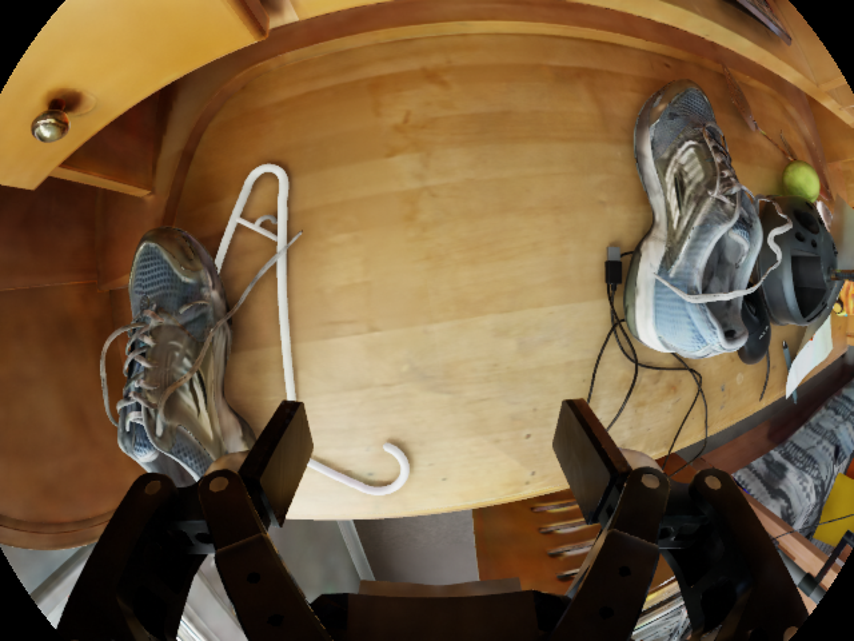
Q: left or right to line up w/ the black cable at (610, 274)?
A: Right.
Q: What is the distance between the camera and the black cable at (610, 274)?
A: About 25.2 centimetres.
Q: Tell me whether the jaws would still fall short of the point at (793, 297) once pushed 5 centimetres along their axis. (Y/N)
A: Y.
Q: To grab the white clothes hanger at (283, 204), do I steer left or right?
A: Left.
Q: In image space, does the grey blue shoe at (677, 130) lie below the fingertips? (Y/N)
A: N.
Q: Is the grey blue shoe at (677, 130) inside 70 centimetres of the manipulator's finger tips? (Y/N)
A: Y.
